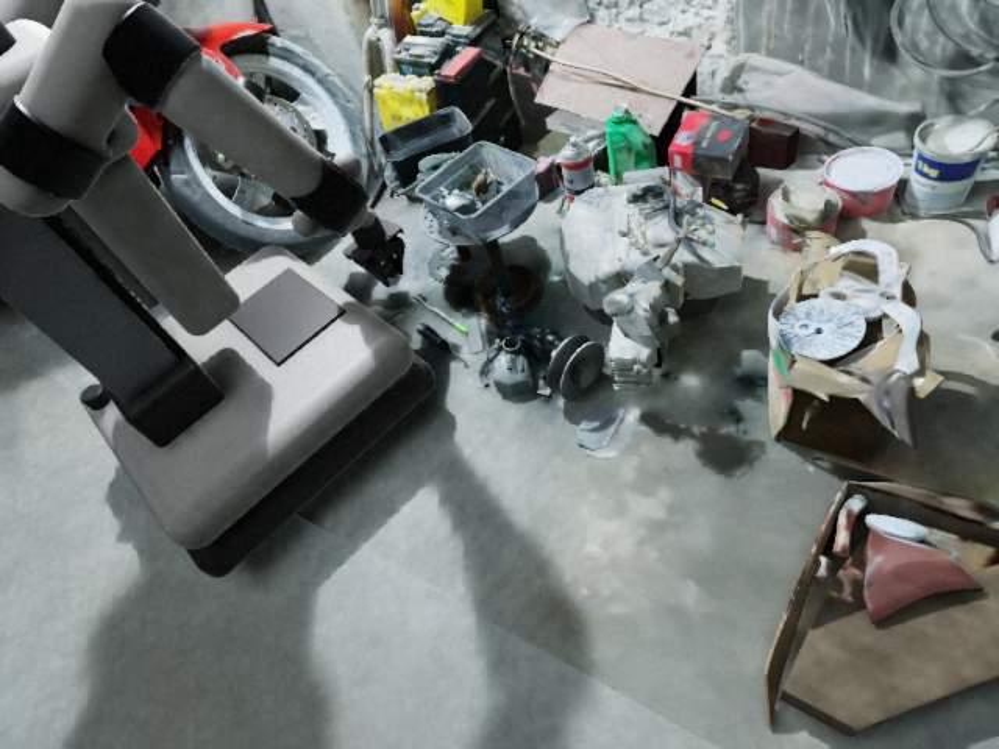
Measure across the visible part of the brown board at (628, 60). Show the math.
Real size ~ 10.3 cm
Opposite edges: (624, 77), (635, 33)
Size in pixels = sqrt((635 - 624)**2 + (77 - 33)**2) = 45 px
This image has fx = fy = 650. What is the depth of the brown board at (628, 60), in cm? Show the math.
Distance from the camera = focal length * real size / size in pixels = 650 * 10.3 / 45 = 148.8 cm
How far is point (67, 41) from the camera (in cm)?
62.9
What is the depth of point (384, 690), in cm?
93.6
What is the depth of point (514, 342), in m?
1.21
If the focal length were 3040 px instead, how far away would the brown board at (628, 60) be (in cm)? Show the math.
Distance from the camera = focal length * real size / size in pixels = 3040 * 10.3 / 45 = 695.8 cm
